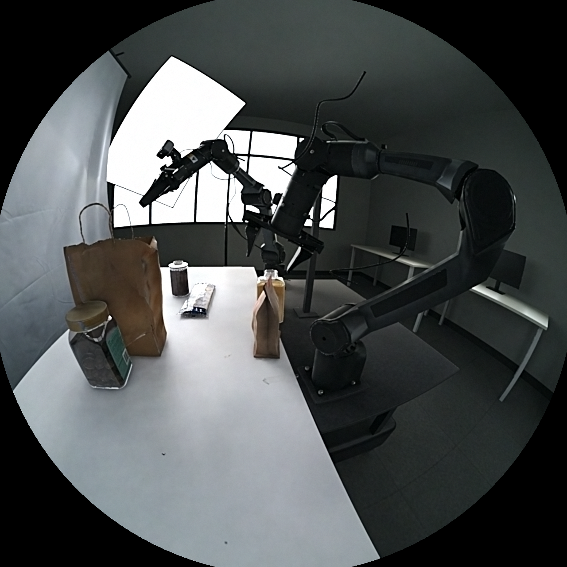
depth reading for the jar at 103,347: 23 cm
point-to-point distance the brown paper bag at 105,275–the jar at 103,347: 14 cm
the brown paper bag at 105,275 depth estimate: 28 cm
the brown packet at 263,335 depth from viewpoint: 42 cm
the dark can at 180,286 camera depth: 69 cm
